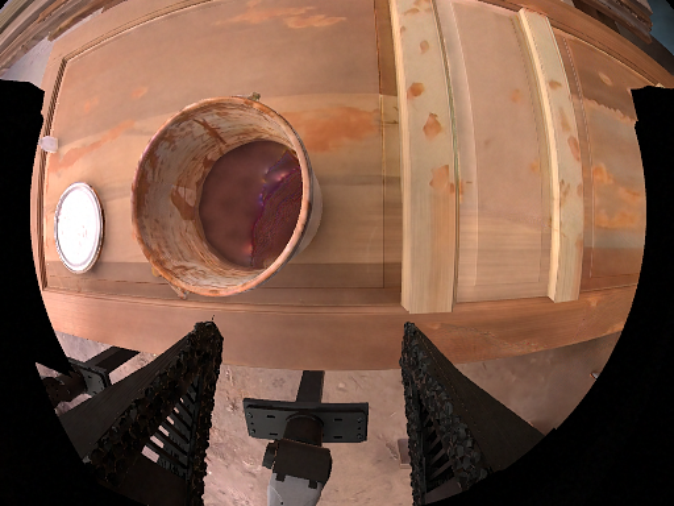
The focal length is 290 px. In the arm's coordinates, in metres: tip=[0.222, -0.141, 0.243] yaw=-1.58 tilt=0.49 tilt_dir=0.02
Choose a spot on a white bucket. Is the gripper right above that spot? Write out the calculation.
White bucket: at (219, 164)
Spot straight below the gripper: (332, 254)
Error right in the image ≈ -0.155 m
Error up in the image ≈ 0.129 m
Image right, in the arm's axes = (cos(yaw), sin(yaw)) = (cos(-1.58), sin(-1.58)) = (-0.009, -1.000)
Image up, in the arm's axes = (-sin(yaw), cos(yaw)) = (1.000, -0.009)
Move = error right × image right + error up × image up = -0.155 × (-0.009, -1.000) + 0.129 × (1.000, -0.009) = (0.130, 0.154) m
Goal = tip + move = (0.222, -0.141) + (0.130, 0.154) = (0.352, 0.013) m
Length of the move = √(0.130² + 0.154²) = 0.202 m
Lined up (within 0.02 m)? 0.202 ≥ 0.02, so no
